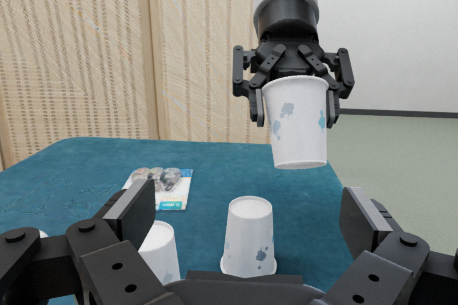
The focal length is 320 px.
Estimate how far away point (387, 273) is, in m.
0.078
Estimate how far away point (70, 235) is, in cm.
9.7
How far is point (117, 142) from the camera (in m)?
0.862
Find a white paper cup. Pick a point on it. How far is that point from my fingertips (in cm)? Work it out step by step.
Where the fingertips would meet: pixel (247, 195), depth ≈ 15.2 cm
White paper cup: pixel (286, 114), depth ≈ 31.7 cm
Forward = object depth - fingertip depth = 31.7 - 15.2 = 16.5 cm
Right of the fingertips ≈ 4.0 cm
Down from the fingertips ≈ -4.5 cm
Distance = √(forward² + right² + down²) = √(16.5² + 4.0² + (-4.5)²) = 17.6 cm
